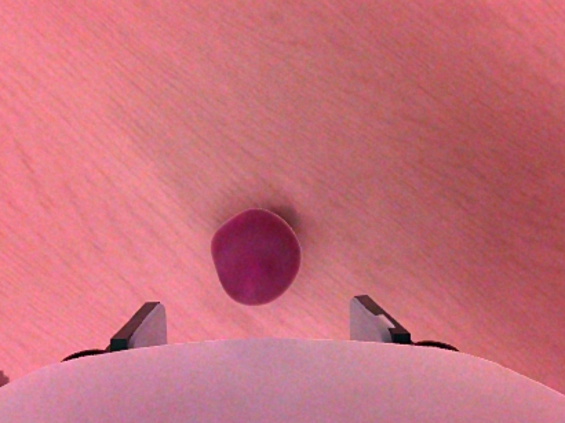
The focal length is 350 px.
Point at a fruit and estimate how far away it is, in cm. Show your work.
Position in the image: (266, 269)
Endpoints: (236, 215), (277, 298)
Size in the image = √((277 − 236)² + (298 − 215)²) = 93 px
Real size ≈ 5.2 cm
Depth = focal length × real size / size in the image = 350 × 5.2 / 93 = 19.6 cm
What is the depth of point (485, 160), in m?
0.224
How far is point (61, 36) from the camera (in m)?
0.218
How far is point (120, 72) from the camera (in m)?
0.220
